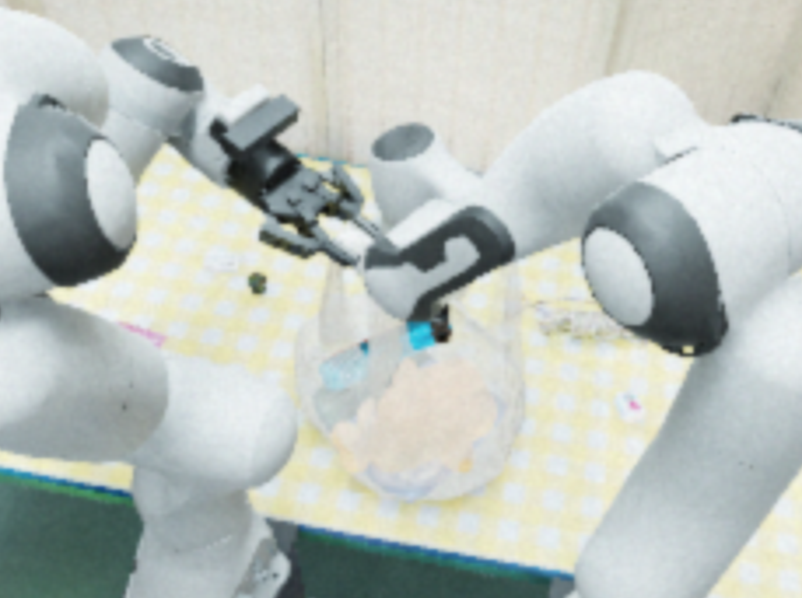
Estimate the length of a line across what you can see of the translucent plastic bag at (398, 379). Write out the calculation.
Actual size ≈ 31.0 cm
Endpoints: (295, 379), (525, 379)
Size in pixels = 525 - 295 = 230 px
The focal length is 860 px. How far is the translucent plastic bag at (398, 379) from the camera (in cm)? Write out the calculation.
Depth = focal length × actual size / size in pixels = 860 × 31.0 / 230 = 115.9 cm
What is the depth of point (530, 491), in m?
1.181
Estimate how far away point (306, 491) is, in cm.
114.4
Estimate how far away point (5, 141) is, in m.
0.487
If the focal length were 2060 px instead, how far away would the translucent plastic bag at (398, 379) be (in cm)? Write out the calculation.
Depth = focal length × actual size / size in pixels = 2060 × 31.0 / 230 = 277.7 cm
